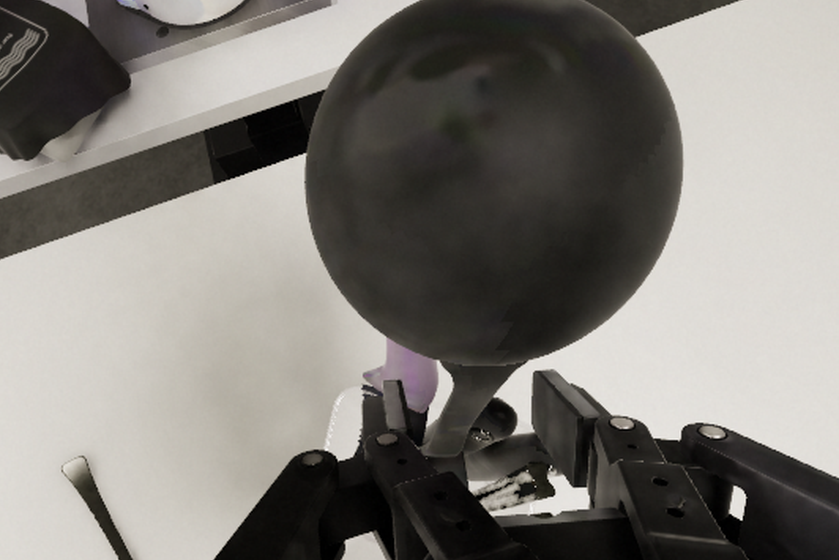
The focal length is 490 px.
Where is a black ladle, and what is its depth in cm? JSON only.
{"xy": [421, 166], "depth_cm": 9.2}
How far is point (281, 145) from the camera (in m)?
0.81
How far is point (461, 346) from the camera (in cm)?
11.3
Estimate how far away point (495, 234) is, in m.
0.09
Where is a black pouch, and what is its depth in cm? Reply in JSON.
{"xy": [5, 46], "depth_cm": 45.1}
